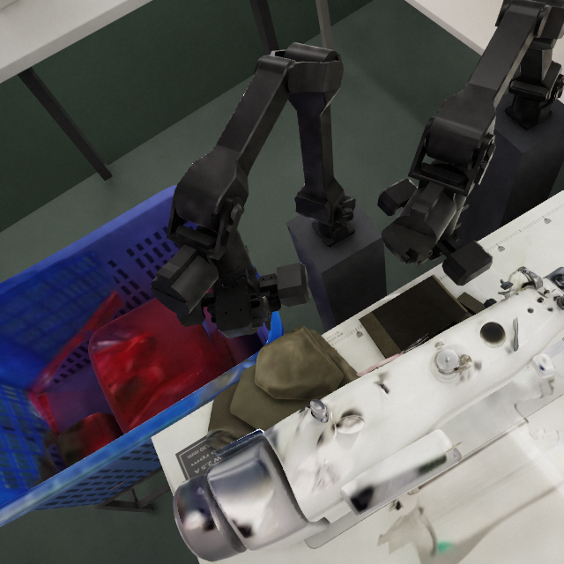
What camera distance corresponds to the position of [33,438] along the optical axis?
3.996 ft

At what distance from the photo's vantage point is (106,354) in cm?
117.8

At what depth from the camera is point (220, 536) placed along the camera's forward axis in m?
0.62

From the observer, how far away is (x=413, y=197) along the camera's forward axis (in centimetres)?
63.2

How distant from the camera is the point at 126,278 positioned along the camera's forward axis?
1238mm

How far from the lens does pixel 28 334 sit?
1210 millimetres

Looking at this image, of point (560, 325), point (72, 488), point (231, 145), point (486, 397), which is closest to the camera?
point (231, 145)

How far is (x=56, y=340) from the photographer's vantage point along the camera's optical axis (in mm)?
1274

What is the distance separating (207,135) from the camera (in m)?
2.17

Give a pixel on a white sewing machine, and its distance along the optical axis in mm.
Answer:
(323, 493), 602 mm

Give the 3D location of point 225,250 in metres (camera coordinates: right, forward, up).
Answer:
(-0.066, 0.601, 0.037)

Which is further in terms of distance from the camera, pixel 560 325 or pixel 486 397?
pixel 486 397

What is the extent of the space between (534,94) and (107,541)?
63.25 inches

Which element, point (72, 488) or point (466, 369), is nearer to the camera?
point (466, 369)

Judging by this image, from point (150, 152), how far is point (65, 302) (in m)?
1.16

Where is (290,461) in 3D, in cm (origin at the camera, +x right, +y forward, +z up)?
(1.0, 62.7, -21.8)

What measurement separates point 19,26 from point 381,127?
1.26 meters

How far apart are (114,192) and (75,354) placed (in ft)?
3.19
